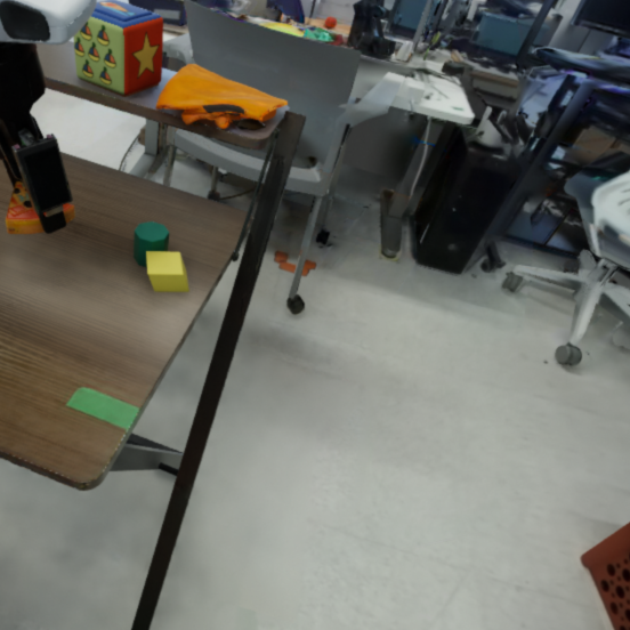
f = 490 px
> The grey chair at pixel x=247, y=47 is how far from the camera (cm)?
115.7
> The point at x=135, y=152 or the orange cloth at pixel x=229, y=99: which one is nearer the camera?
orange cloth at pixel x=229, y=99
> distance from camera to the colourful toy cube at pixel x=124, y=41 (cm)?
53.3
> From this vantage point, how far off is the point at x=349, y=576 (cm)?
108.5
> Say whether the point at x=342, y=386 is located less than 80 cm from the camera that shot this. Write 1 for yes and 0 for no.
0
